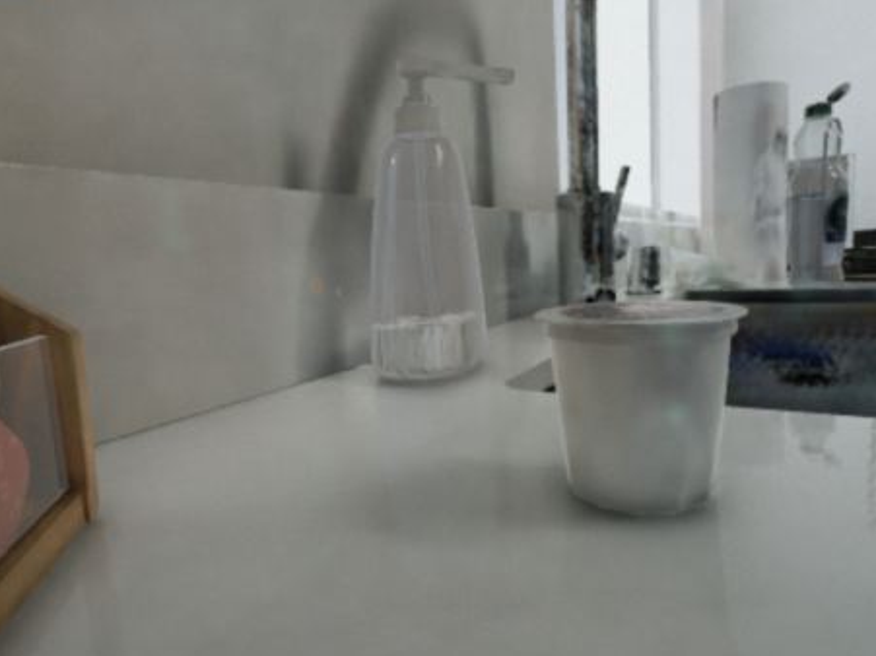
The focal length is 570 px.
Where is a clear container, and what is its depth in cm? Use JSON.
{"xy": [428, 290], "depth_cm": 28.2}
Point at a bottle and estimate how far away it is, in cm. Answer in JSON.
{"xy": [826, 247], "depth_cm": 67.5}
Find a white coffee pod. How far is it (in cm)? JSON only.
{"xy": [673, 352], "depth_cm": 12.2}
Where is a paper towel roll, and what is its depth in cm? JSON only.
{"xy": [752, 123], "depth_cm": 80.4}
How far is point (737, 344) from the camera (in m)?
0.719
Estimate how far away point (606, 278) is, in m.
0.497
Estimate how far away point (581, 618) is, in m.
0.097
